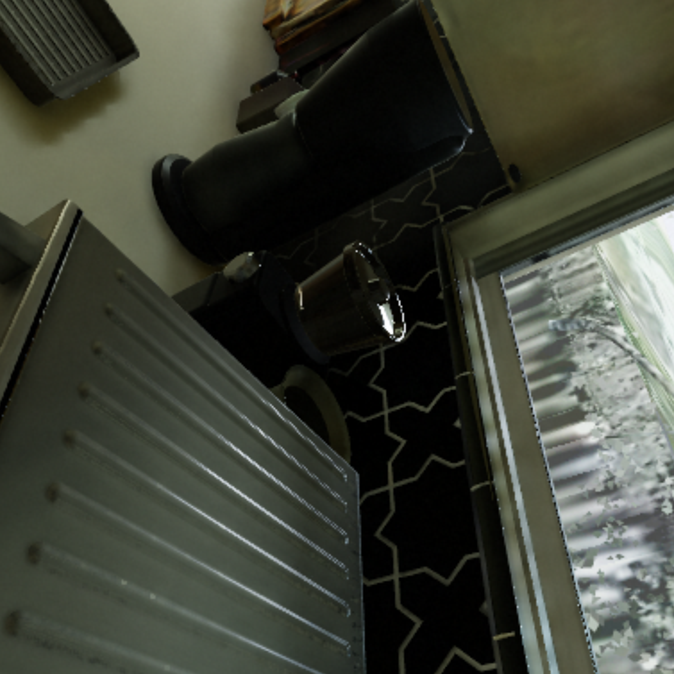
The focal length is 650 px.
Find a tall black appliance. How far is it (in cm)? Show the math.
Location: (252, 158)
Edges: (186, 201), (305, 145)
Apparent size = √((305 − 186)² + (201 − 145)²) = 132 px
Actual size ≈ 18.7 cm
Distance from the camera = focal length × actual size / apparent size = 650 × 18.7 / 132 = 92.1 cm
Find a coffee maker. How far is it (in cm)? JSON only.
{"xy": [367, 117], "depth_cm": 78.9}
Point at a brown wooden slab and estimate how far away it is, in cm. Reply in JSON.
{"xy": [315, 0], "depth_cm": 152.6}
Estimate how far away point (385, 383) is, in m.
0.812
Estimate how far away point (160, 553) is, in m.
0.317
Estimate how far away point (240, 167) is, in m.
0.865
